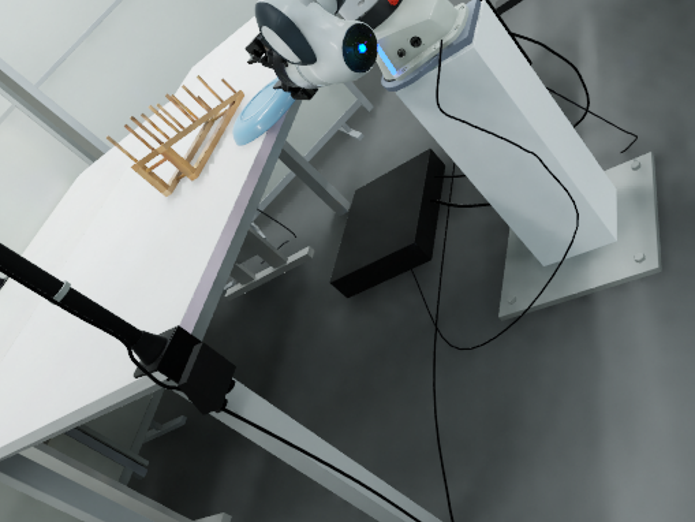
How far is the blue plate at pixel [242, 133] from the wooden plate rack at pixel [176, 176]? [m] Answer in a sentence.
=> The Euclidean distance from the blue plate at pixel [242, 133] to the wooden plate rack at pixel [176, 176] measures 0.26 m.
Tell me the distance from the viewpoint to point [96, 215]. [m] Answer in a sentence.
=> In camera coordinates, point [96, 215] has a depth of 2.01 m.
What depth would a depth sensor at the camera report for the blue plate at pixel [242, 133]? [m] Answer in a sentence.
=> The z-distance from the camera to the blue plate at pixel [242, 133] is 1.42 m.
